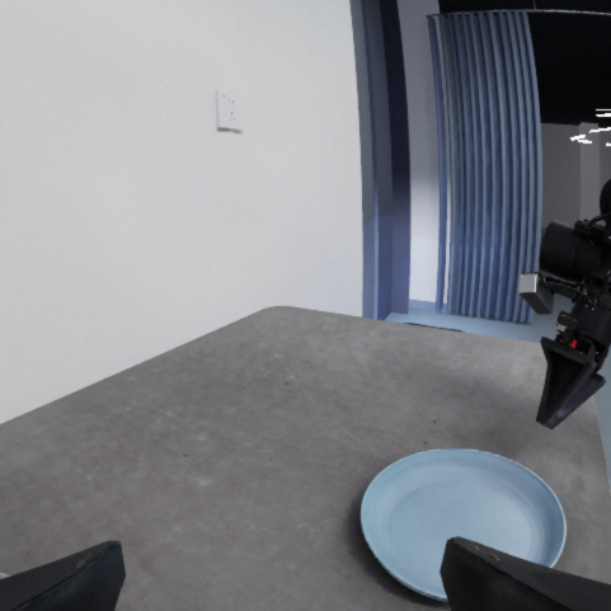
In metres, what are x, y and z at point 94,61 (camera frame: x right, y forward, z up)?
(-0.350, 0.512, 0.416)

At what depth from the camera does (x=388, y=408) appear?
54.0cm

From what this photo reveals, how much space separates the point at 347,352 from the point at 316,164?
2.278ft

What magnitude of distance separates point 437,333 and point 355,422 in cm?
38.5

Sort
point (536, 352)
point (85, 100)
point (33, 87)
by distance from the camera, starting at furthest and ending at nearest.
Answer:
point (536, 352)
point (85, 100)
point (33, 87)

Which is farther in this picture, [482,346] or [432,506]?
[482,346]

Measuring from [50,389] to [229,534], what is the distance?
41.5 centimetres

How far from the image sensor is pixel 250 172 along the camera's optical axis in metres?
0.92

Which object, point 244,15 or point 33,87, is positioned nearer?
point 33,87

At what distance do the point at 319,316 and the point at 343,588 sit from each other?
713 mm

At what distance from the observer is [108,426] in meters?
0.49

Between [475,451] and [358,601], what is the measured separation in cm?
21.1

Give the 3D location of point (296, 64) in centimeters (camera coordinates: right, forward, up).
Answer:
(-1.6, 102.0, 71.4)

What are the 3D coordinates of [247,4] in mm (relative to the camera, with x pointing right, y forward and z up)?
(-135, 798, 771)

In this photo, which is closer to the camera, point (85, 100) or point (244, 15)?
point (85, 100)

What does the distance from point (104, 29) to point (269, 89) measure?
0.50 metres

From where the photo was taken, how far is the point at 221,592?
25.7cm

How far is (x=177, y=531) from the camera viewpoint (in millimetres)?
320

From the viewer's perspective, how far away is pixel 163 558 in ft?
0.94

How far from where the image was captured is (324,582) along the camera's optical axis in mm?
270

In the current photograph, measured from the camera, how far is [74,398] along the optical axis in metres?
0.56

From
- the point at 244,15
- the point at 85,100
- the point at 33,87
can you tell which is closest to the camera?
the point at 33,87

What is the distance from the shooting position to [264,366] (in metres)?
0.69
